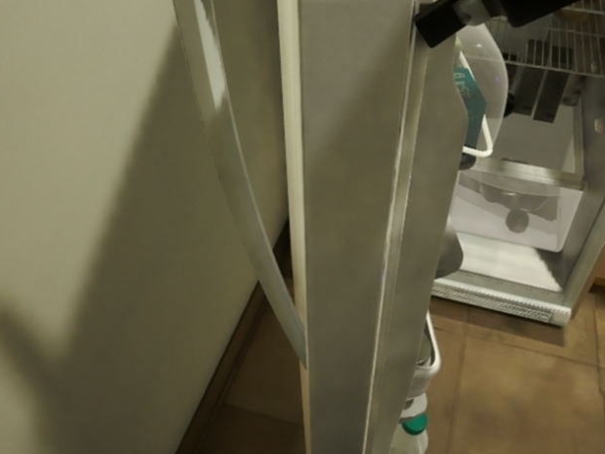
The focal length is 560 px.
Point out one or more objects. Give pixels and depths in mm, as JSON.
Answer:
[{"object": "fridge door", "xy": [364, 47], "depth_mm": 316}, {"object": "crisper drawer", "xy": [534, 206], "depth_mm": 1438}]

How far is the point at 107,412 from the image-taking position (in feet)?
3.017

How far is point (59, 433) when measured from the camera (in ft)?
2.648

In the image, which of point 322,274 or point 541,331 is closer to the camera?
point 322,274

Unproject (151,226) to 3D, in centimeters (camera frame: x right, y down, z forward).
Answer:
(-23.4, -0.4, 91.3)

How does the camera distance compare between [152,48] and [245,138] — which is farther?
[245,138]

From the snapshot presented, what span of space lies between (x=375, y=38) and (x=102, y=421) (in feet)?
2.614

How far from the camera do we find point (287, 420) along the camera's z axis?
1.366 meters

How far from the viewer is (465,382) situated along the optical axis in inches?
55.33

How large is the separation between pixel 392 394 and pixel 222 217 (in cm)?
57.4

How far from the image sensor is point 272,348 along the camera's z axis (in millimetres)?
1498

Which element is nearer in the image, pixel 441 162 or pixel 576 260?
pixel 441 162

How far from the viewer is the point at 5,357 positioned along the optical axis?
66.9 cm

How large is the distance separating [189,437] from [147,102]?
78.0 cm

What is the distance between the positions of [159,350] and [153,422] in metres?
0.150

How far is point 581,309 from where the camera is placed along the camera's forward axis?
1.533 meters

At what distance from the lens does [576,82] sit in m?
1.533

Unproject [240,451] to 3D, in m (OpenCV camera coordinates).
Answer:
(-0.133, 0.502, 1.323)
